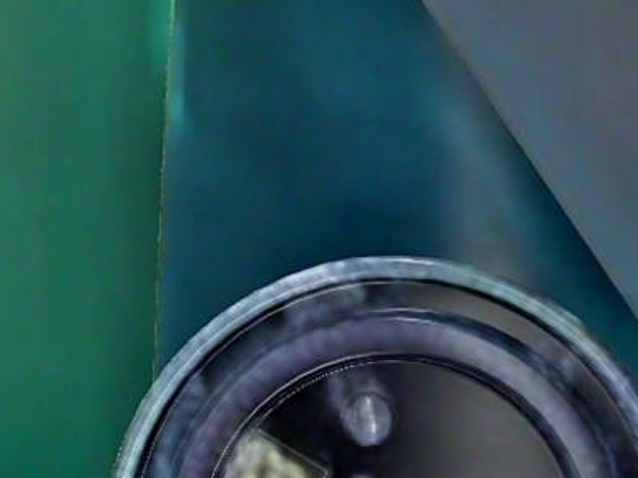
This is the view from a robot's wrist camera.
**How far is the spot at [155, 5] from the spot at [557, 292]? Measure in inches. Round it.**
roughly 4 inches

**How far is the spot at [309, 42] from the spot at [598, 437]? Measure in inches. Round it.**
roughly 4 inches

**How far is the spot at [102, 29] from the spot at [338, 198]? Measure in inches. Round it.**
roughly 2 inches

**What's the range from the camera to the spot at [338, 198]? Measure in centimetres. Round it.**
roughly 21 centimetres

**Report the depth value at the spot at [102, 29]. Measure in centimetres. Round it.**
roughly 21 centimetres

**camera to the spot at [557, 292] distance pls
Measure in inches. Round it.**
roughly 8 inches

